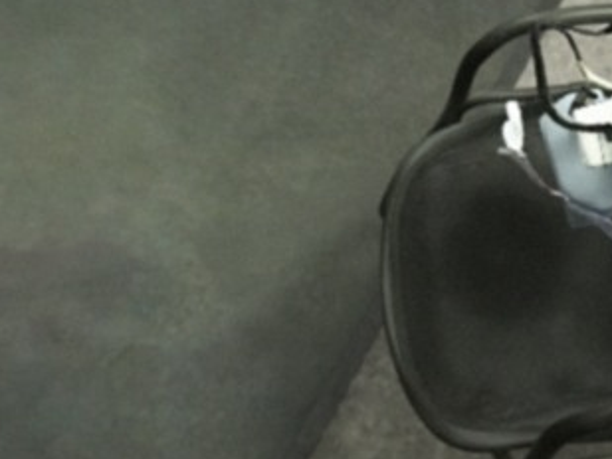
Is the black mesh chair at (x=547, y=372) nearer to the point the photo was taken from than the spot at pixel (x=151, y=123)? -> yes
Is the spot at pixel (x=529, y=236) nearer to the point the photo was taken from than the spot at pixel (x=343, y=367)? -> yes
Along the viewing direction, how far away is the spot at pixel (x=135, y=361)? (Unit: m) -> 1.97 metres or so.
Distance of the spot at pixel (x=325, y=272) from the lens? (Unit: m) -> I'd estimate 2.05 metres.
Looking at this photo, what's the depth of the spot at pixel (x=113, y=145)? (Unit: m) -> Looks like 2.18 metres.
In this image, is the spot at pixel (x=262, y=398) over 2.9 metres away from the camera? -> no
